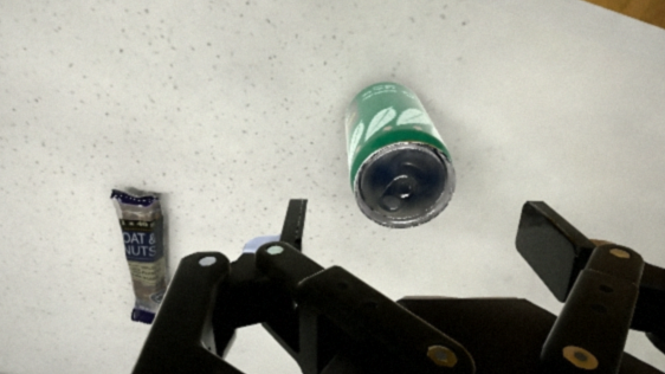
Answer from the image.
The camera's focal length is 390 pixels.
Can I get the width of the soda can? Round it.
Approx. 0.05 meters.

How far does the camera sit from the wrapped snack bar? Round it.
Approx. 0.34 meters.

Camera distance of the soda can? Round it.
Approx. 0.21 meters.

